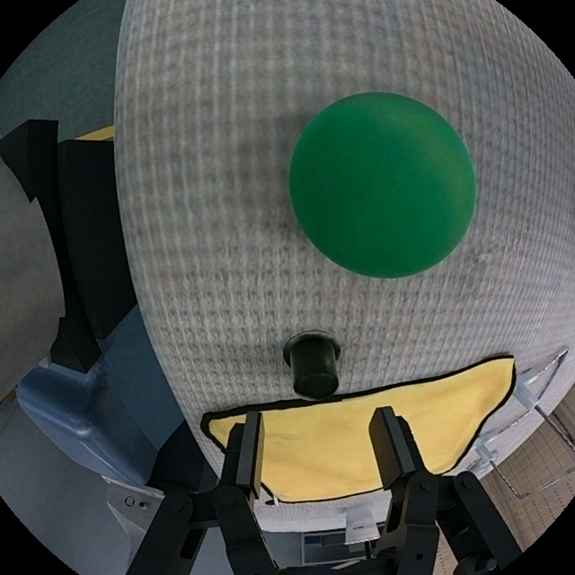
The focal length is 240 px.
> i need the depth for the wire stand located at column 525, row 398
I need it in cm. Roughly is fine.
15
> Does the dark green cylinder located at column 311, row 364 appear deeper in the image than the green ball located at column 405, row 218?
Yes.
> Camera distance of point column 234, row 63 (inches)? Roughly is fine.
3
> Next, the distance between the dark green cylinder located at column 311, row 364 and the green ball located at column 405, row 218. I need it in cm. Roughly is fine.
9
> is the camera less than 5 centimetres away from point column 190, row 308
No.
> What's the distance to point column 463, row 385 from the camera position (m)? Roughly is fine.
0.16
